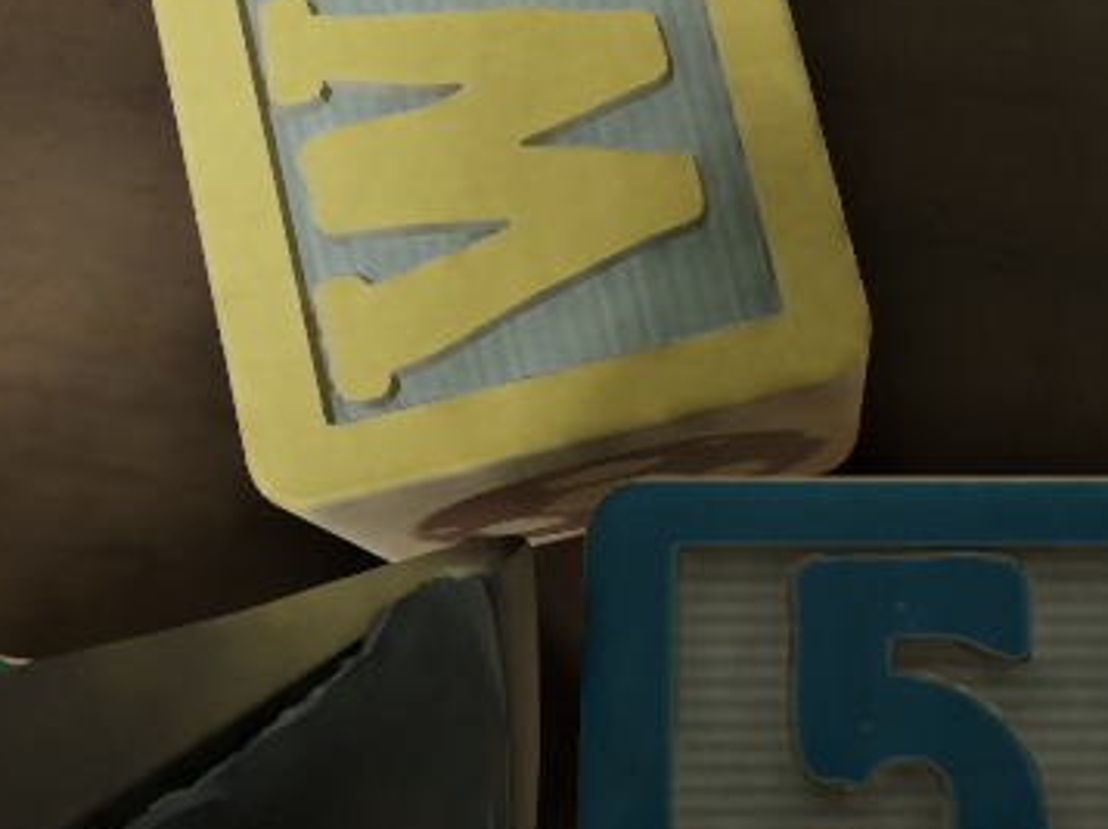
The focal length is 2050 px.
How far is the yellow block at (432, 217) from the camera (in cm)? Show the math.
Physical size ≈ 3.0 cm
Edge pixels: (208, 270), (818, 126)
Apparent size = √((818 − 208)² + (270 − 126)²) = 627 px
Distance from the camera = focal length × physical size / apparent size = 2050 × 3.0 / 627 = 9.8 cm
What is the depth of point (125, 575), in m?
0.126
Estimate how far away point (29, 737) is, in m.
0.053
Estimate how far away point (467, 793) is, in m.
0.078
